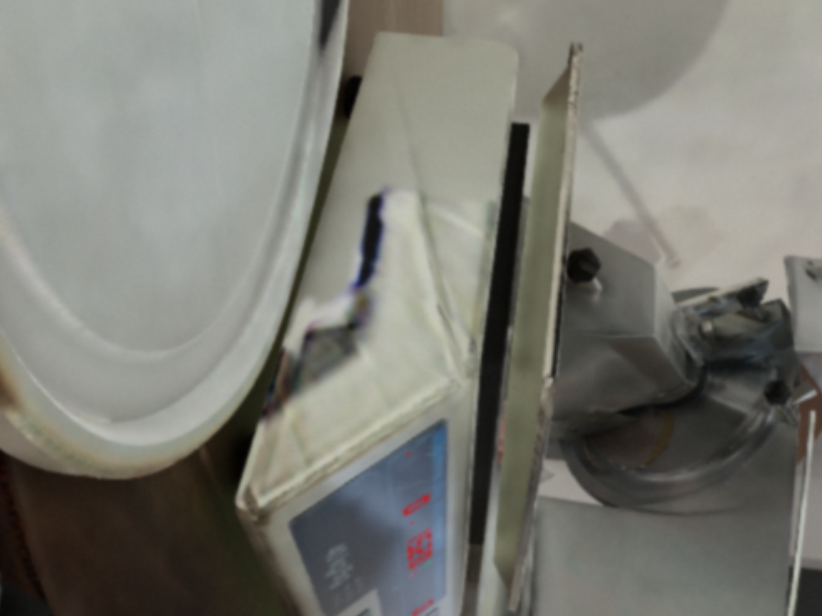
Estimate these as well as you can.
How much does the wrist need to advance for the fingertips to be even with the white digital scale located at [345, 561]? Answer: Looks like 14.0 centimeters.
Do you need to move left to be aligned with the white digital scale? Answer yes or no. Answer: yes
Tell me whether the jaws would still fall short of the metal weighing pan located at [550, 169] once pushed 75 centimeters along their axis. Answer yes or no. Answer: no
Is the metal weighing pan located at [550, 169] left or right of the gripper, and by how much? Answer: Estimate: 5.6 centimeters to the right.
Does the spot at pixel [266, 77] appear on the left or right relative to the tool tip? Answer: Left, as far as I can tell.
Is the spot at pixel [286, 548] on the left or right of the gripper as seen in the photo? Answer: The answer is left.
